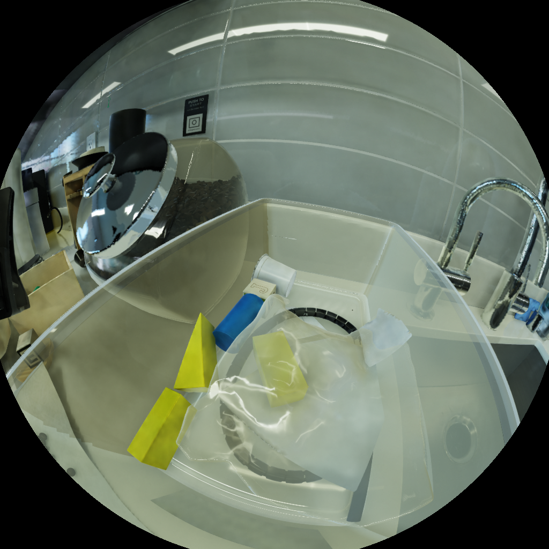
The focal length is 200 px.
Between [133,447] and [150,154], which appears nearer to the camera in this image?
[133,447]

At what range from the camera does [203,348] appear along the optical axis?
0.135 meters

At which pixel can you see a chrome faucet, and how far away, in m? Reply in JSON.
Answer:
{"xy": [452, 239], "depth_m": 0.183}

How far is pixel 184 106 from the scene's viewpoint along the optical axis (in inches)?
9.25

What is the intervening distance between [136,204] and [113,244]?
3.4 cm

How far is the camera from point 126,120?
177mm

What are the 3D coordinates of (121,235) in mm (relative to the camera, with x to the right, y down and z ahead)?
(-107, -27, 108)

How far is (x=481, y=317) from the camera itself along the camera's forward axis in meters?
0.230

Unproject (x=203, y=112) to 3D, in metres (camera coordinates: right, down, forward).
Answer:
(-0.119, -0.272, 0.238)

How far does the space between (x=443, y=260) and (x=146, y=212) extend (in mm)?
332

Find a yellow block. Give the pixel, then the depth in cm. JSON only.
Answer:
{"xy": [158, 439], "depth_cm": 7.6}

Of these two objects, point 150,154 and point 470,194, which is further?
point 470,194

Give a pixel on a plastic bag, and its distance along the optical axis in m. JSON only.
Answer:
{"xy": [308, 440], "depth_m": 0.092}

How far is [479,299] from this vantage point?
25.3 cm

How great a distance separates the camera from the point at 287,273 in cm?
23.3

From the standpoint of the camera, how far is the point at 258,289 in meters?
0.215

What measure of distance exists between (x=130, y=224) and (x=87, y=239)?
59mm

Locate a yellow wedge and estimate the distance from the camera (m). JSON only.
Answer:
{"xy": [198, 381], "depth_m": 0.115}

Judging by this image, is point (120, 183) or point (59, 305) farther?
point (59, 305)

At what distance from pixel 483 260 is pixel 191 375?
18.42 inches

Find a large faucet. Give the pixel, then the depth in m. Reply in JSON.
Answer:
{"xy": [491, 314], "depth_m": 0.202}

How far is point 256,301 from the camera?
0.196 meters

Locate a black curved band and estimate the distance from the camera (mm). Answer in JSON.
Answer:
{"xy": [310, 312], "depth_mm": 220}
